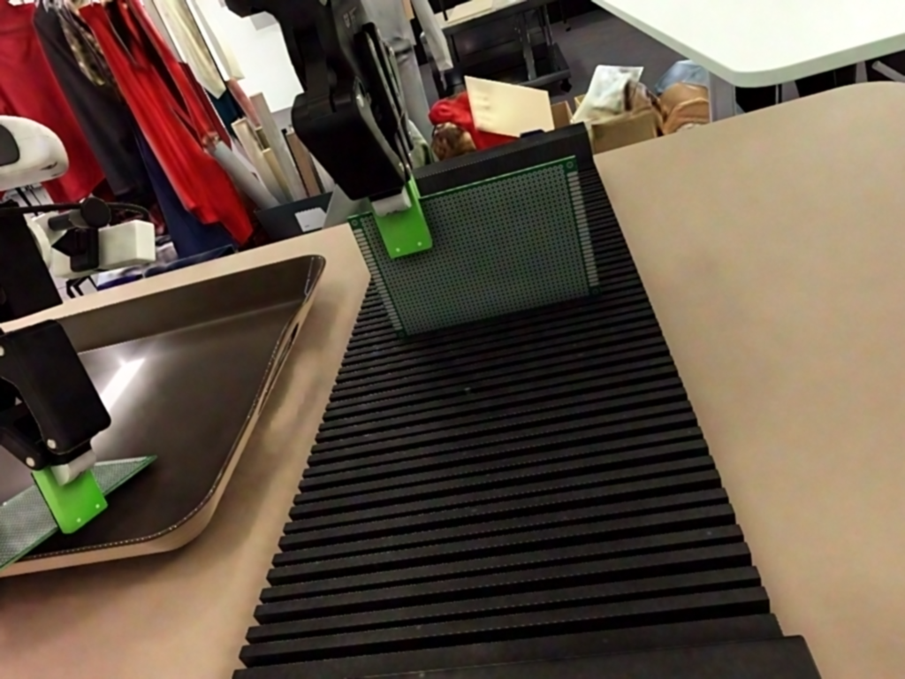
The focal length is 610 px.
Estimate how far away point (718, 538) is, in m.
0.20
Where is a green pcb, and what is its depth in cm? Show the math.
Position in the image: (492, 243)
Endpoints: (373, 283), (588, 225)
Span in pixels = √((588 - 373)² + (283 - 225)²) = 223 px
Real span ≈ 12.0 cm
Distance = focal length × real span / span in pixels = 610 × 12.0 / 223 = 32.8 cm
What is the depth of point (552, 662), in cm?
15.9
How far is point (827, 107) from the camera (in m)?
0.52
